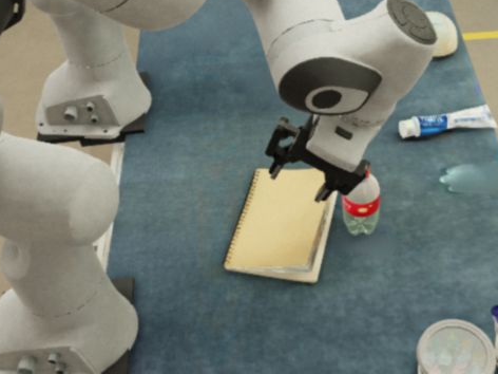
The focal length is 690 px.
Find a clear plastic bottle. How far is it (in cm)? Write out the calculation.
Location: (359, 216)
Edge pixels: (343, 203), (379, 203)
Size in pixels = 379 - 343 = 36 px
Real size: about 5.5 cm
Distance from the camera = focal length * real size / size in pixels = 690 * 5.5 / 36 = 105.4 cm
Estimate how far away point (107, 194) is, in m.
0.73
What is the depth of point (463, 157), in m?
1.20
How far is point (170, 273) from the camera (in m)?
1.08
